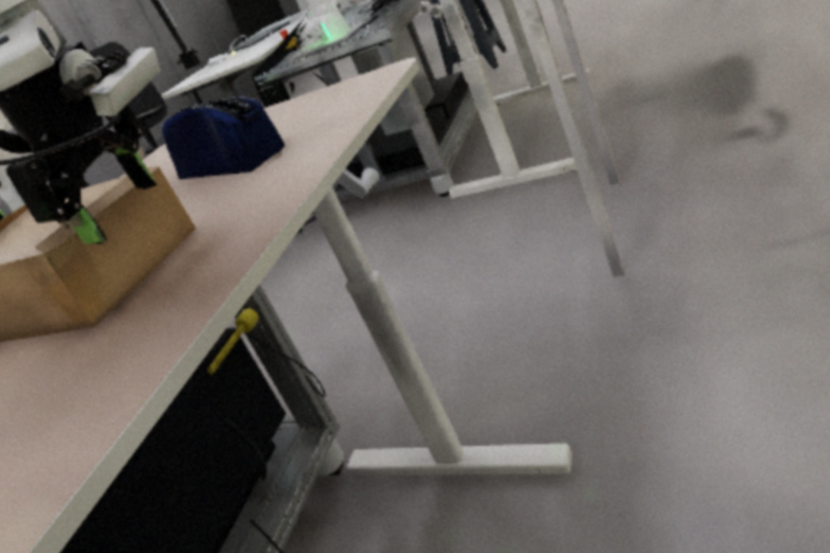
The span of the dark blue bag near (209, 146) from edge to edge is 0.11 meters.
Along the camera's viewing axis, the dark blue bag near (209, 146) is 0.97 meters out.
